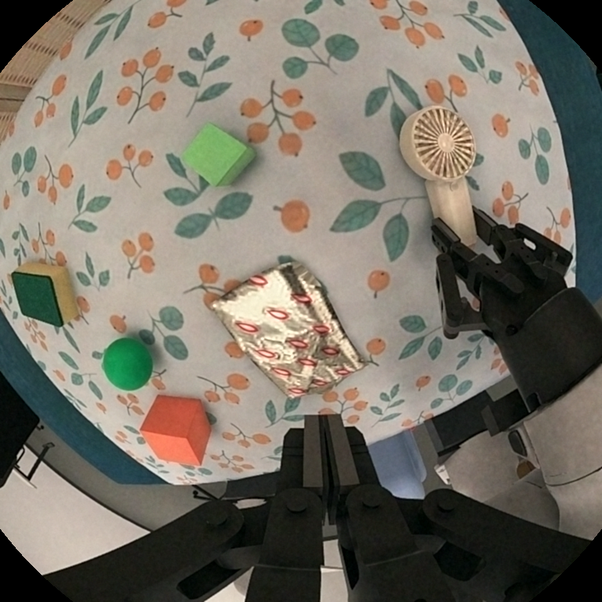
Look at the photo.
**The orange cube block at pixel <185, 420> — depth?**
10.8 in

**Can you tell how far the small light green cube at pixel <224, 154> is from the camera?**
6.2 in

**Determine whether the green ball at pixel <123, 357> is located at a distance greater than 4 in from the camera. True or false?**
true

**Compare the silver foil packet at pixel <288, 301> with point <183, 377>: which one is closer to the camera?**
the silver foil packet at pixel <288, 301>

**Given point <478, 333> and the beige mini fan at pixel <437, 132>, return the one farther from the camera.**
point <478, 333>

